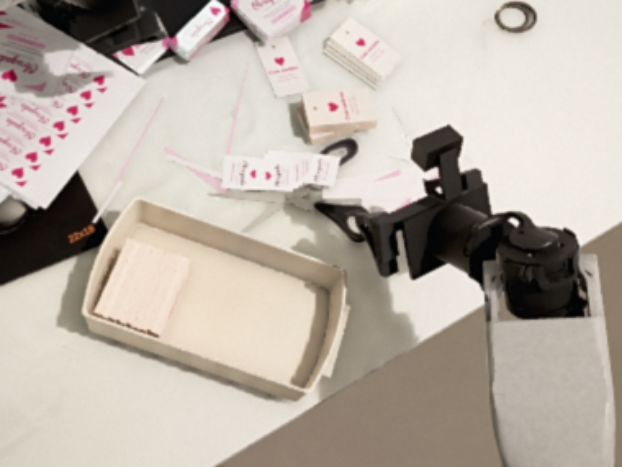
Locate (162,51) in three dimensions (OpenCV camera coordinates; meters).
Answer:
(-0.186, -0.228, 0.968)

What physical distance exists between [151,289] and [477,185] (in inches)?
13.63

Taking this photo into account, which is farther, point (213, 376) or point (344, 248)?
point (344, 248)

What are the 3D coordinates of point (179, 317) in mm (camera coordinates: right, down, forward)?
(-144, 91, 843)

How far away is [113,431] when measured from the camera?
790 mm

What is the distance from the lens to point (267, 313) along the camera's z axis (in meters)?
0.865

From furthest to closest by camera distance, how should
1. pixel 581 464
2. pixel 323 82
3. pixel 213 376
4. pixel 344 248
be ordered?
pixel 323 82 → pixel 344 248 → pixel 213 376 → pixel 581 464

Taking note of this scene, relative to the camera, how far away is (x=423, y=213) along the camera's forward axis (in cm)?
73.8

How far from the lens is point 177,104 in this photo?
3.148 ft

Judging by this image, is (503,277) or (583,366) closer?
(583,366)

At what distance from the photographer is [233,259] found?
2.896ft

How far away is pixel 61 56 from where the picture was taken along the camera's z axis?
92.3 cm

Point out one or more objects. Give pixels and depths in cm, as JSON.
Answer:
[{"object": "cream open box", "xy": [295, 315], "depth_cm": 87.1}, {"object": "black handled scissors", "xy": [338, 213], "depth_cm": 92.9}]

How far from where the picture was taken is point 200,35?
96.5 centimetres

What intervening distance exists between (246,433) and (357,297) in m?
0.203

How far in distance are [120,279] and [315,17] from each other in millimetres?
476

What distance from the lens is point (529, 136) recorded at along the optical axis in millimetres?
1048

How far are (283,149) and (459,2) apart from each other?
37.2 cm
